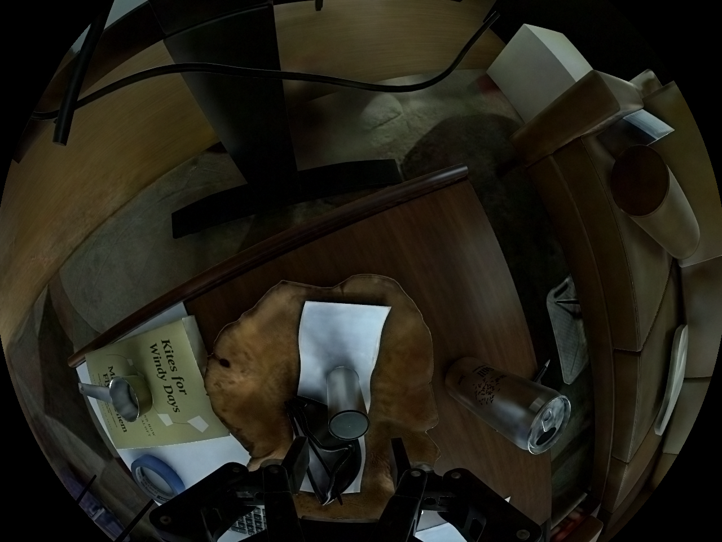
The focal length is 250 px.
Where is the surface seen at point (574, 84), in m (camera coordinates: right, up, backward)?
(0.472, 0.411, -0.303)

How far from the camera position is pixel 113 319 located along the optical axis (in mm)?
550

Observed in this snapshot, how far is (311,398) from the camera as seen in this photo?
244mm

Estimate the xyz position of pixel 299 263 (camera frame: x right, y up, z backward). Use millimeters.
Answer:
(-66, 8, -269)

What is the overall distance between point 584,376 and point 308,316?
1.336 m

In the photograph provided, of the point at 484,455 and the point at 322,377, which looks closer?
the point at 322,377

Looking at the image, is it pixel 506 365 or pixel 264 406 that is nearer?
pixel 264 406

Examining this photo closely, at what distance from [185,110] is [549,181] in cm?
123.8

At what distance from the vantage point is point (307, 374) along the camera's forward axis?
0.775 feet

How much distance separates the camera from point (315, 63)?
736 mm

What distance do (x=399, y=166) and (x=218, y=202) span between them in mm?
525

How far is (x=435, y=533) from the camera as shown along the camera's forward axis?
0.847 feet

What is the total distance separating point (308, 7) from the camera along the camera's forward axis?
76.7cm

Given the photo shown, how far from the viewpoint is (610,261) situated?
1.400 ft

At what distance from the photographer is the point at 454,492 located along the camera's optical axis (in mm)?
74

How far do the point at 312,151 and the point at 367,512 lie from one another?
0.826 meters

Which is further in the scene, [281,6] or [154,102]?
[281,6]

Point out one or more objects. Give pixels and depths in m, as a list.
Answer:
- bolster cushion [626,190]: 0.313 m
- silver measuring scoop [131,402]: 0.185 m
- white paper strip [329,335]: 0.231 m
- blue masking tape [163,471]: 0.197 m
